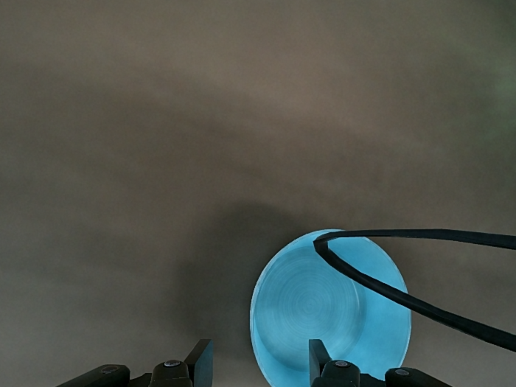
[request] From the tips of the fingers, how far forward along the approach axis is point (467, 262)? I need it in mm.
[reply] 146
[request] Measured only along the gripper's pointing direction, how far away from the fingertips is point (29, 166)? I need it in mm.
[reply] 46
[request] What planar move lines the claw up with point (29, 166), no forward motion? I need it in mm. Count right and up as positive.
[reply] (-161, +109)
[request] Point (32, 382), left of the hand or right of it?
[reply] left
